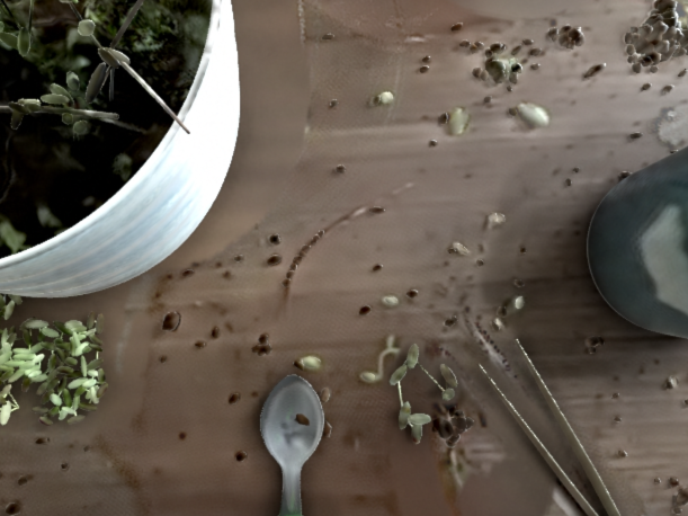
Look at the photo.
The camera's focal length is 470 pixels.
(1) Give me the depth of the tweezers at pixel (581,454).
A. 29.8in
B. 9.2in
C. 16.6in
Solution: B. 9.2in
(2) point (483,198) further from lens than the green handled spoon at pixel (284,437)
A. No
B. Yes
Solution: B. Yes
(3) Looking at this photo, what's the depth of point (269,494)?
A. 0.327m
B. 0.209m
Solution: B. 0.209m
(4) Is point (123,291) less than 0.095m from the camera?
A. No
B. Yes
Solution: A. No
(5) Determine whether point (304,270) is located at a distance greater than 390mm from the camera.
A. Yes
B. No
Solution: B. No
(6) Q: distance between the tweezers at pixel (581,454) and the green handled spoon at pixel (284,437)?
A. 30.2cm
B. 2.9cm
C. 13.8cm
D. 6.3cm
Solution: C. 13.8cm
